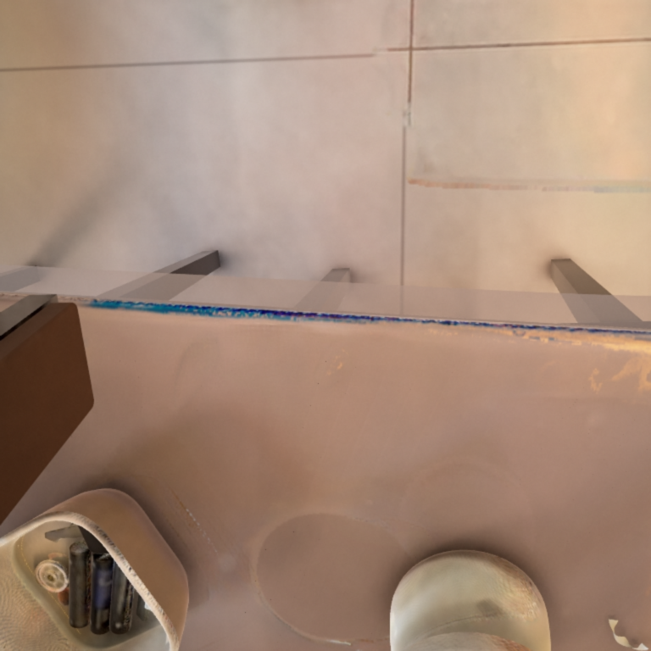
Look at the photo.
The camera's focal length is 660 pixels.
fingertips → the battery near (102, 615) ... 0.29 metres
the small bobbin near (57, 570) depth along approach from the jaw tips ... 0.17 metres
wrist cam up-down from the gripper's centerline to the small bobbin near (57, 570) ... down by 0.19 metres
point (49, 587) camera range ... 0.32 metres
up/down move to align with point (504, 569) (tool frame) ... down by 0.16 metres
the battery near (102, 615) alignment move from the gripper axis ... left by 0.12 metres, down by 0.21 metres
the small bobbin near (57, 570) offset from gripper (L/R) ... left by 0.14 metres
